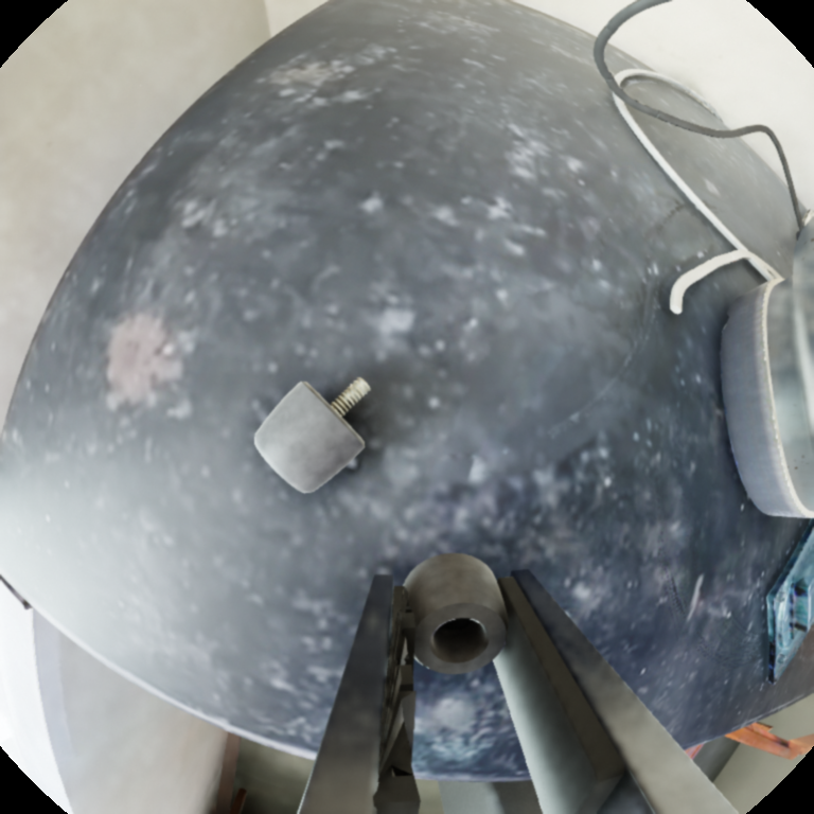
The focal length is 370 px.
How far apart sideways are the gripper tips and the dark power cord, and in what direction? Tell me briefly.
Roughly 11.3 centimeters to the right.

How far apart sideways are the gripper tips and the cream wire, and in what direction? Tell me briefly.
Roughly 12.1 centimeters to the right.

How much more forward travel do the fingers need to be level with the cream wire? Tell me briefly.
5.1 centimeters more.

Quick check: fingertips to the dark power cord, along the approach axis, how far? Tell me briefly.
Approx. 5.7 centimeters.

